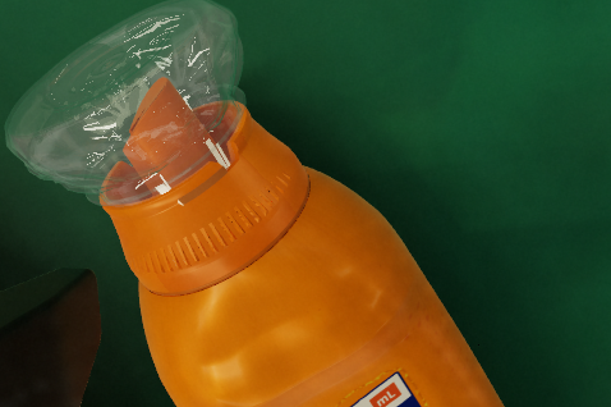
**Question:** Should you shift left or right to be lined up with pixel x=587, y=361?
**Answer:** right

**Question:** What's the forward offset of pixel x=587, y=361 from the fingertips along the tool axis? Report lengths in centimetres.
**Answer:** 21.7 centimetres

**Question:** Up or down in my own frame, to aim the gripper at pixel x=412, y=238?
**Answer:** down

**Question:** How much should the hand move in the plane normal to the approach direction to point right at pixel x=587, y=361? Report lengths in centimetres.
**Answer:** right 8.5 centimetres / down 13.9 centimetres

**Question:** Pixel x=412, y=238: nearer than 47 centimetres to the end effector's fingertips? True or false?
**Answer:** true

